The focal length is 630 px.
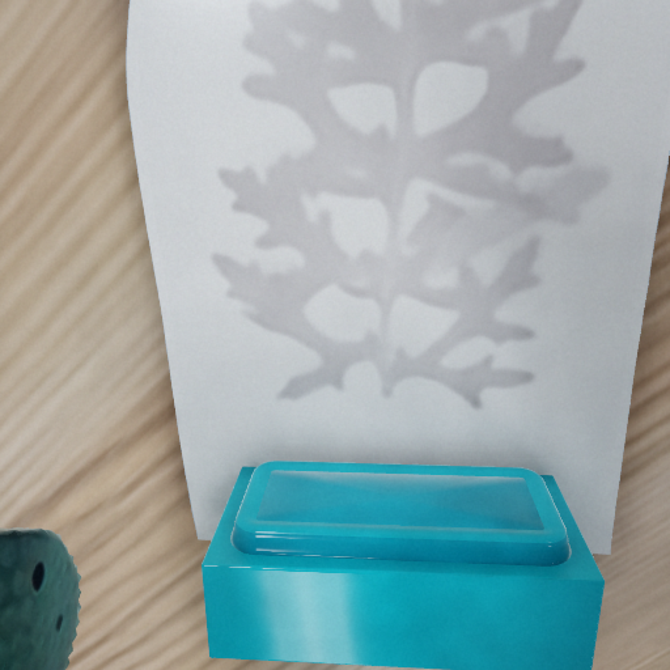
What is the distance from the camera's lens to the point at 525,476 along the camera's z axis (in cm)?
12.0

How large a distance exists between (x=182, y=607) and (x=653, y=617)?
0.362 feet

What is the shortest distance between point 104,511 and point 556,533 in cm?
9.9

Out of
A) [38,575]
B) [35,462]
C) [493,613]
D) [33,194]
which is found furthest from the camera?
[35,462]

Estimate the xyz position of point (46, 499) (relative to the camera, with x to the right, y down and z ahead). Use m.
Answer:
(-0.066, 0.038, 0.145)

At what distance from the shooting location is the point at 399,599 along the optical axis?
0.101m

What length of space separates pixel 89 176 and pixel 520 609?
0.352ft

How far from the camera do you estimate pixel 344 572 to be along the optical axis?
0.101m

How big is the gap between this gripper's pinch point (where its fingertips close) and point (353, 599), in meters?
0.012

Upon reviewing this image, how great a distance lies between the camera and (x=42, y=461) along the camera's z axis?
0.142 m

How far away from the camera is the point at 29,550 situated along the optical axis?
0.245ft

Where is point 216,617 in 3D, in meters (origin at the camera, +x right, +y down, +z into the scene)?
(-0.020, 0.047, 0.105)

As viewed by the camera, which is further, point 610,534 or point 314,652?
point 610,534

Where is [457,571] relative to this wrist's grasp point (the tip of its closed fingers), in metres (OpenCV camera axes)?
(0.010, 0.002, 0.006)

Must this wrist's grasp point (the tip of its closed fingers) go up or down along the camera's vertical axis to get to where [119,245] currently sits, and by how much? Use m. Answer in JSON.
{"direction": "up", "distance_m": 0.053}

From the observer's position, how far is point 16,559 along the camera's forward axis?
0.073 m

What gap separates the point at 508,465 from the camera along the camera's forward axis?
0.128 metres

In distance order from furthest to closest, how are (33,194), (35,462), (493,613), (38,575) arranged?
(35,462), (33,194), (493,613), (38,575)

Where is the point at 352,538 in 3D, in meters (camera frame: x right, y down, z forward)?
(0.003, 0.033, 0.103)

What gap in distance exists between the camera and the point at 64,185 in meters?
0.120

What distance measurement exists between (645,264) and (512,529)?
0.171 feet

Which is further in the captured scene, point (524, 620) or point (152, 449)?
point (152, 449)

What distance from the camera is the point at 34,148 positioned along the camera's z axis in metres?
0.118

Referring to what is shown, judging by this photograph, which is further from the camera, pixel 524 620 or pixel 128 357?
pixel 128 357

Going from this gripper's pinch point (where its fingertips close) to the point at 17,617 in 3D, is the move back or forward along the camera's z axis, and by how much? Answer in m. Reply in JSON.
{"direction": "back", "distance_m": 0.022}

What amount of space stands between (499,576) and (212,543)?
47mm

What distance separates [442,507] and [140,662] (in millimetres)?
100
